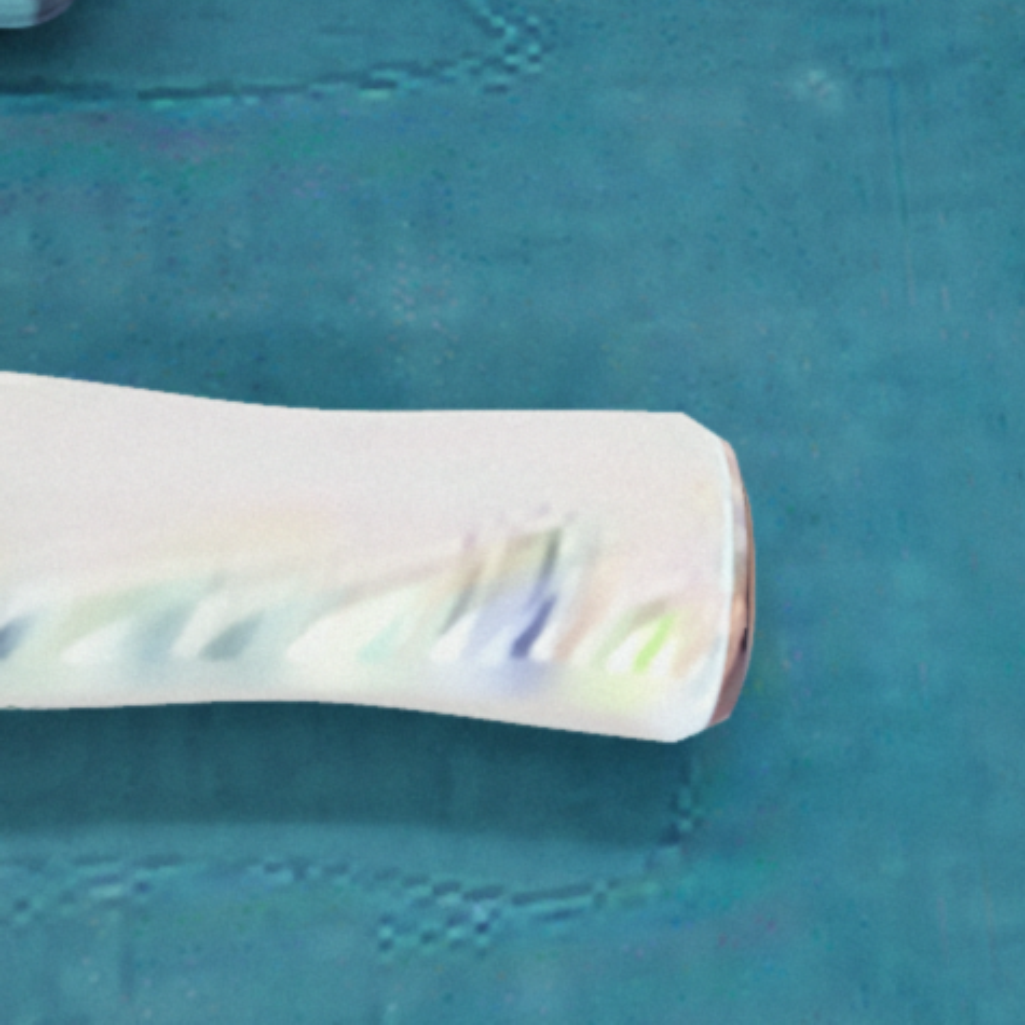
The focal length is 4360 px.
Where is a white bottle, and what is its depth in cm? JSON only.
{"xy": [607, 620], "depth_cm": 85.1}
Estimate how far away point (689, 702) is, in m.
0.863
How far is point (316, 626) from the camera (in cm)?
84.3
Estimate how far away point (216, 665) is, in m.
0.845
